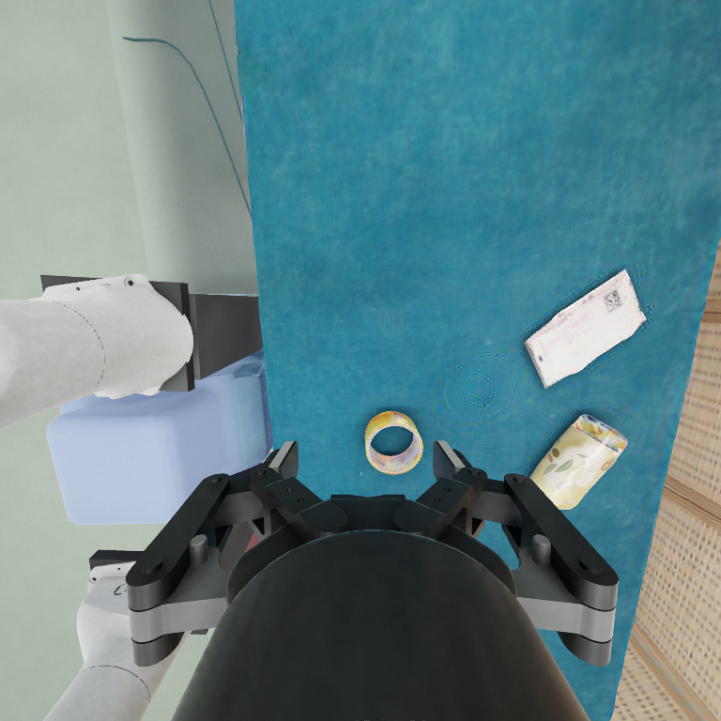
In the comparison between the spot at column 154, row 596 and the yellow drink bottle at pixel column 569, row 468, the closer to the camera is the spot at column 154, row 596.
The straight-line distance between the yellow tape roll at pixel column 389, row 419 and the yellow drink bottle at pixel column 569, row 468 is 29.8 centimetres.
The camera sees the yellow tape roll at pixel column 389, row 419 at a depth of 45.2 centimetres.
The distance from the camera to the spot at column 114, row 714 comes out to 36.2 centimetres.
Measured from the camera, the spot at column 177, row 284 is 42.0 centimetres away.
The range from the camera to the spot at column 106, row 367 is 31.0 centimetres.
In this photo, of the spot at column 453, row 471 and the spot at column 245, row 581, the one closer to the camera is the spot at column 245, row 581.
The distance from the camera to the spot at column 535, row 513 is 10.4 centimetres.
